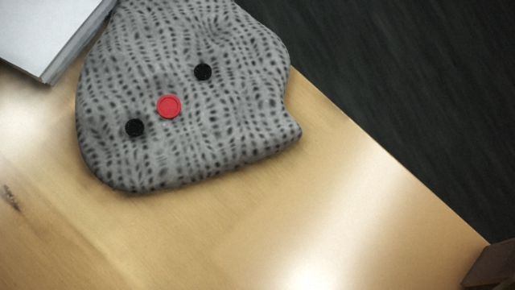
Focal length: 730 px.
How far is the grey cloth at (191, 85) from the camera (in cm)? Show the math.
Physical span ≈ 18.3 cm
Endpoints: (74, 106), (290, 68)
Span in pixels = √((290 − 74)² + (106 − 68)²) = 219 px
Depth = focal length × physical span ÷ span in pixels = 730 × 18.3 ÷ 219 = 61.0 cm
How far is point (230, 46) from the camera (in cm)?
62.3
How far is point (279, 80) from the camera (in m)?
0.62
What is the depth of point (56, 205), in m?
0.59
